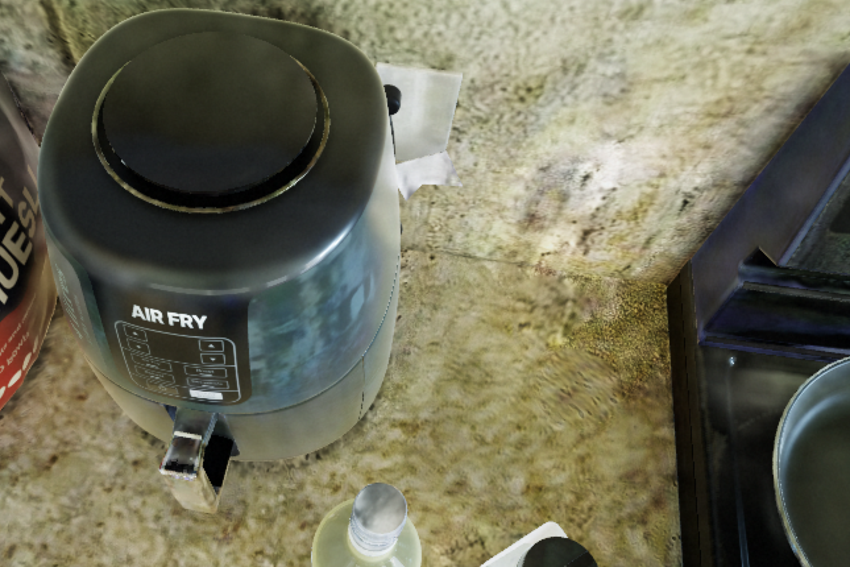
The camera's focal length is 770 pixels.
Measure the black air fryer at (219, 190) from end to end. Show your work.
Actual size: about 28.7 cm
Opposite edges: (207, 411), (230, 12)
Size in the image = sqrt((230 - 207)^2 + (411 - 12)^2) = 400 px
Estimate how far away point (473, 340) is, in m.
0.806
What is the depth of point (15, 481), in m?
0.725
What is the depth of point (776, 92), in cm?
59.4
